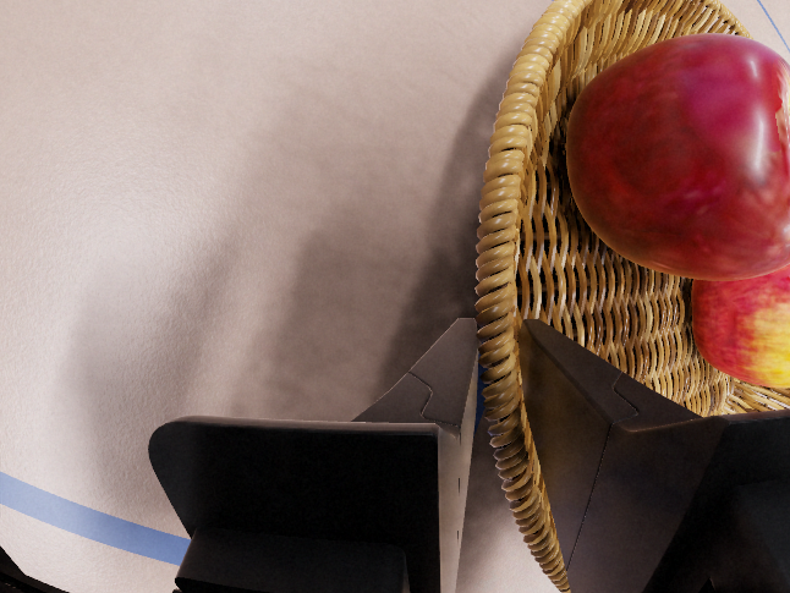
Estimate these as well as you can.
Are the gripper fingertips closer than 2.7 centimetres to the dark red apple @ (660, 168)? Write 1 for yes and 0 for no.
0
